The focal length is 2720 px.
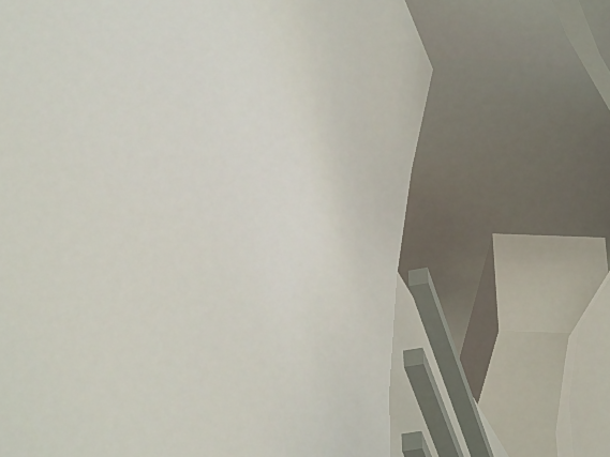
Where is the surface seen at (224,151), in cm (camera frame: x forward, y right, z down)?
(59.1, -1.7, -1.7)

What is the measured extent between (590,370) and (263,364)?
25.3cm

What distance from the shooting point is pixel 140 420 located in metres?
0.523

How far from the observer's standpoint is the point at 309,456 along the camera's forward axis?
1.930 feet

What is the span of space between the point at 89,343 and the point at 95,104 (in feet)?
0.189

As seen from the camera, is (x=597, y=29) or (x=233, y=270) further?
(x=597, y=29)

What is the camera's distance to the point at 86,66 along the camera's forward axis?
0.552m

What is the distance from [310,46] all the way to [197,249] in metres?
0.089

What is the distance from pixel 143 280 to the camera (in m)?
0.544

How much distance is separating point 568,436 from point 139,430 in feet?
0.988

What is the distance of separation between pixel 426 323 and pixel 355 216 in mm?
55

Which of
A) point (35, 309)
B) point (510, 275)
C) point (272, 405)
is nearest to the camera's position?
point (35, 309)

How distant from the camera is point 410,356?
67.2 cm

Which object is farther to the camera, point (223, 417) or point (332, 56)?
point (332, 56)

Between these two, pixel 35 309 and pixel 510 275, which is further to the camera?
pixel 510 275

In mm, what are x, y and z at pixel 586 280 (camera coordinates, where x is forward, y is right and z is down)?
(854, 88, 16)

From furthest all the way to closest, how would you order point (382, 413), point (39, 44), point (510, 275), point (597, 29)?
point (510, 275), point (597, 29), point (382, 413), point (39, 44)

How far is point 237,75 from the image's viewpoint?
1.982 ft

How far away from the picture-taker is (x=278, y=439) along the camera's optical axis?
57.2cm

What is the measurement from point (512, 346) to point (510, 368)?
0.014 metres

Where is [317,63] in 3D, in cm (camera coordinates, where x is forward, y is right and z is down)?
(64.2, 0.3, -3.9)

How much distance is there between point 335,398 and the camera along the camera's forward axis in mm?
615

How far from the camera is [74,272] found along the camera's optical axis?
52.2 centimetres
